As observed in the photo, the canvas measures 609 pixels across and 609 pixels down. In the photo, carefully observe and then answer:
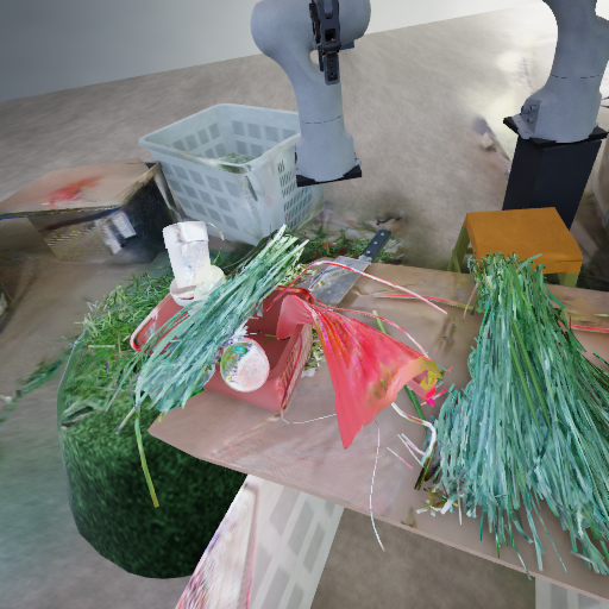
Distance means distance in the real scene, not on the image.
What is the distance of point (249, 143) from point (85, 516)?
1516 millimetres

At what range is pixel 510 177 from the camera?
1.161m

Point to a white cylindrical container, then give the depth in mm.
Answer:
[181,251], 542 mm

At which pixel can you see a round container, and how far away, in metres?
[246, 362], 0.435 metres

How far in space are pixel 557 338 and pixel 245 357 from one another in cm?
40.7

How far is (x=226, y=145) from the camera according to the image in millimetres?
1828

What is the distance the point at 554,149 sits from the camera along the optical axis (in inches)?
38.45

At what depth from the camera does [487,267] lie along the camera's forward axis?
61.8 cm

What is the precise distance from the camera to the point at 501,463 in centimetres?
42.8

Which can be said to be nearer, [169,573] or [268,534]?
[268,534]

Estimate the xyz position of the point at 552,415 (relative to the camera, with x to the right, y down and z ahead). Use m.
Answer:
(0.271, 0.122, 0.427)

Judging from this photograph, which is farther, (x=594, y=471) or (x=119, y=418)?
(x=119, y=418)

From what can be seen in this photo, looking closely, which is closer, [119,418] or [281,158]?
[119,418]

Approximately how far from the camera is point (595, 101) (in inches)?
36.62

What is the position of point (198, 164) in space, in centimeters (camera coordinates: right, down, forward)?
(-37.2, -48.9, 136.5)

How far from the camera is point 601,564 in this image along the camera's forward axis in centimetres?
35.3

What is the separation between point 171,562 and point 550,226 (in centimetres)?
111.0

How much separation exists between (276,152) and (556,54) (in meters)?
0.762

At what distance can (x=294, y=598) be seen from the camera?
1.967 feet
